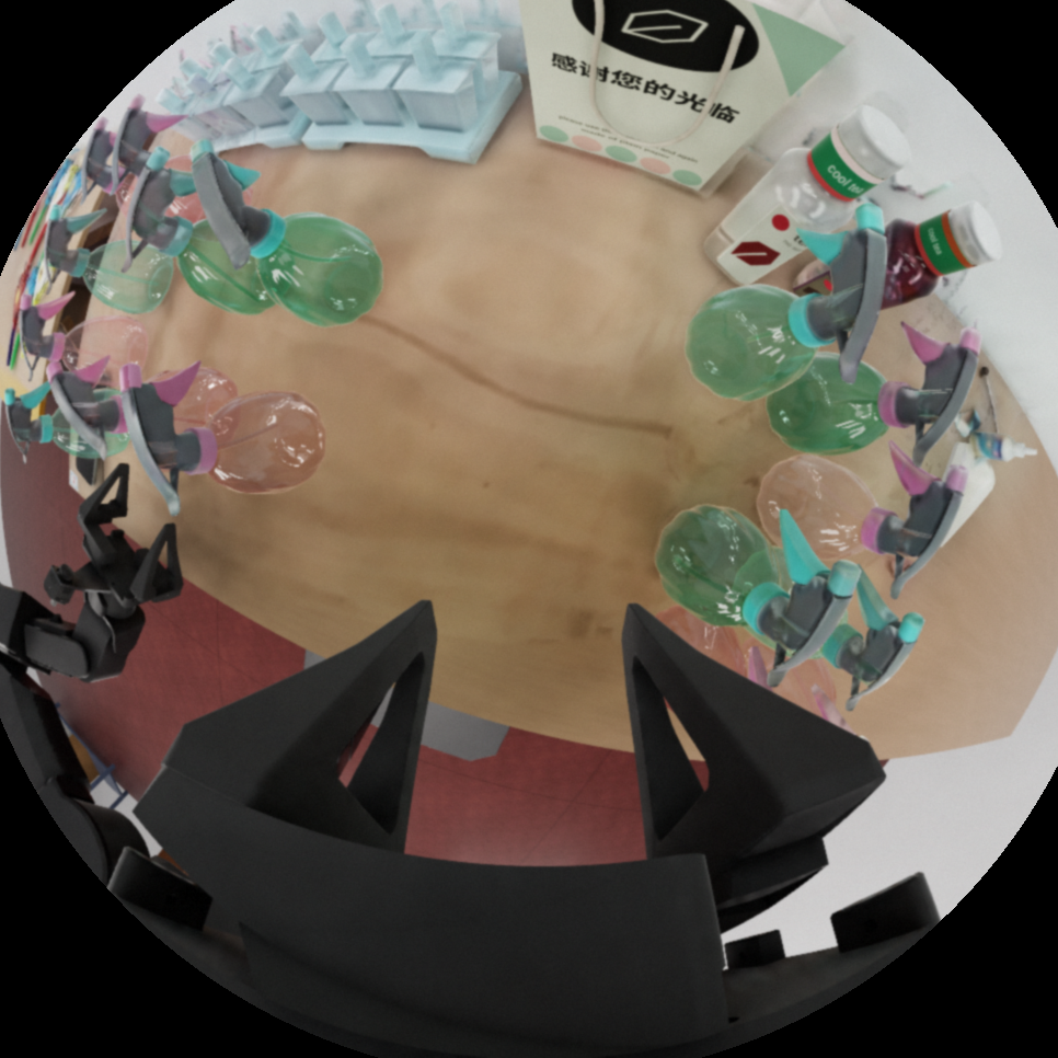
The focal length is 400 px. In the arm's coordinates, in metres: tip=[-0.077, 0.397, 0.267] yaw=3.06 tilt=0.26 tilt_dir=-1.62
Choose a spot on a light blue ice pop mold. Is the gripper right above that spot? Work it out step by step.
Light blue ice pop mold: at (359, 84)
Where the gripper would land: (538, 491)
Offset right in the picture ≈ -0.151 m
Offset up in the picture ≈ 0.354 m
Picture right, in the arm's axes = (cos(yaw), sin(yaw)) = (cos(3.06), sin(3.06)) = (-0.997, 0.082)
Picture up, in the arm's axes = (-sin(yaw), cos(yaw)) = (-0.082, -0.997)
Move = offset right * picture right + offset up * picture up = -0.151 * (-0.997, 0.082) + 0.354 * (-0.082, -0.997) = (0.122, -0.365) m
Target = tip + move = (-0.077, 0.397) + (0.122, -0.365) = (0.045, 0.032) m
Distance to move = sqrt(0.122^2 + (-0.365)^2) = 0.385 m
Lined up (within 0.02 m)? 0.385 >= 0.02, so no
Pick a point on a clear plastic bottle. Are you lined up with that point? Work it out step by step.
Clear plastic bottle: at (826, 170)
Where the gripper would land: (538, 491)
Offset right in the picture ≈ 0.158 m
Offset up in the picture ≈ 0.211 m
Picture right, in the arm's axes = (cos(yaw), sin(yaw)) = (cos(3.06), sin(3.06)) = (-0.997, 0.082)
Picture up, in the arm's axes = (-sin(yaw), cos(yaw)) = (-0.082, -0.997)
Move = offset right * picture right + offset up * picture up = 0.158 * (-0.997, 0.082) + 0.211 * (-0.082, -0.997) = (-0.175, -0.197) m
Target = tip + move = (-0.077, 0.397) + (-0.175, -0.197) = (-0.252, 0.200) m
Distance to move = sqrt((-0.175)^2 + (-0.197)^2) = 0.264 m
Lined up (within 0.02 m)? 0.264 >= 0.02, so no
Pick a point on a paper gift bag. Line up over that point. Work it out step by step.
Paper gift bag: at (654, 61)
Where the gripper would land: (538, 491)
Offset right in the picture ≈ 0.064 m
Offset up in the picture ≈ 0.275 m
Picture right, in the arm's axes = (cos(yaw), sin(yaw)) = (cos(3.06), sin(3.06)) = (-0.997, 0.082)
Picture up, in the arm's axes = (-sin(yaw), cos(yaw)) = (-0.082, -0.997)
Move = offset right * picture right + offset up * picture up = 0.064 * (-0.997, 0.082) + 0.275 * (-0.082, -0.997) = (-0.086, -0.269) m
Target = tip + move = (-0.077, 0.397) + (-0.086, -0.269) = (-0.163, 0.128) m
Distance to move = sqrt((-0.086)^2 + (-0.269)^2) = 0.282 m
Already lined up (within 0.02 m)? 0.282 >= 0.02, so no
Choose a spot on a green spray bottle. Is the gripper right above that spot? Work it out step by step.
Green spray bottle: at (308, 285)
Where the gripper would land: (538, 491)
Offset right in the picture ≈ -0.158 m
Offset up in the picture ≈ 0.156 m
Picture right, in the arm's axes = (cos(yaw), sin(yaw)) = (cos(3.06), sin(3.06)) = (-0.997, 0.082)
Picture up, in the arm's axes = (-sin(yaw), cos(yaw)) = (-0.082, -0.997)
Move = offset right * picture right + offset up * picture up = -0.158 * (-0.997, 0.082) + 0.156 * (-0.082, -0.997) = (0.145, -0.168) m
Target = tip + move = (-0.077, 0.397) + (0.145, -0.168) = (0.068, 0.229) m
Distance to move = sqrt(0.145^2 + (-0.168)^2) = 0.222 m
Lined up (within 0.02 m)? 0.222 >= 0.02, so no
